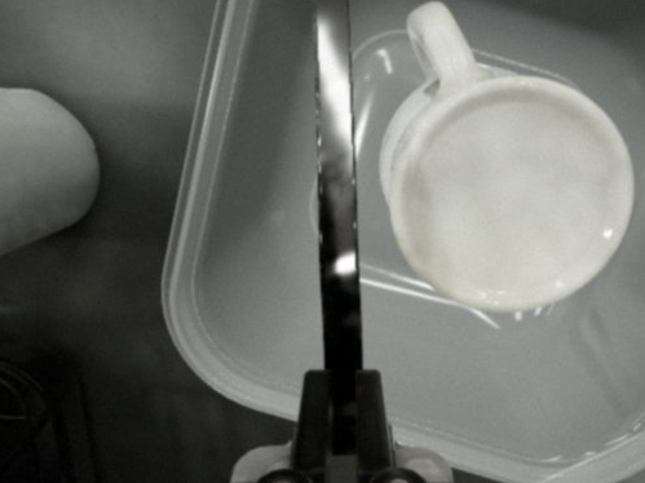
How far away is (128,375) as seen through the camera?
310mm

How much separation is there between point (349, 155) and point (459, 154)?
0.042 metres

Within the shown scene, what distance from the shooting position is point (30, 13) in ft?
0.880

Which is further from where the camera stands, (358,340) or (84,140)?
(84,140)

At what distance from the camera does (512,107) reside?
0.168 m

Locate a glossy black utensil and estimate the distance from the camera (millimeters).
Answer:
(345, 292), 146 millimeters

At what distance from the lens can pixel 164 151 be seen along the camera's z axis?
0.277 meters

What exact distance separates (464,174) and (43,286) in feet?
0.745

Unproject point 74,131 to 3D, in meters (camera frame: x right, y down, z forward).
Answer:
(-0.111, -0.050, 0.269)

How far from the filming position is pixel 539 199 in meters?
0.174

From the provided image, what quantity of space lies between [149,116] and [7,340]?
0.469ft

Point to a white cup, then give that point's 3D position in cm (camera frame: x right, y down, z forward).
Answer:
(500, 159), at (5.4, -2.5, 17.2)

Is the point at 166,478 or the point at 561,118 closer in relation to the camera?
the point at 561,118

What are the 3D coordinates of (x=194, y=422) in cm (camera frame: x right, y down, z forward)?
(-6.7, 9.6, 31.2)

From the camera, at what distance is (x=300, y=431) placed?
126 mm

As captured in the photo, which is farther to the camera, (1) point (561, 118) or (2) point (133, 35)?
(2) point (133, 35)

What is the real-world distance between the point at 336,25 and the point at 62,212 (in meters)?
0.163

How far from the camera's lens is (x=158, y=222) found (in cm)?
28.6

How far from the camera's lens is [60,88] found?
10.83 inches
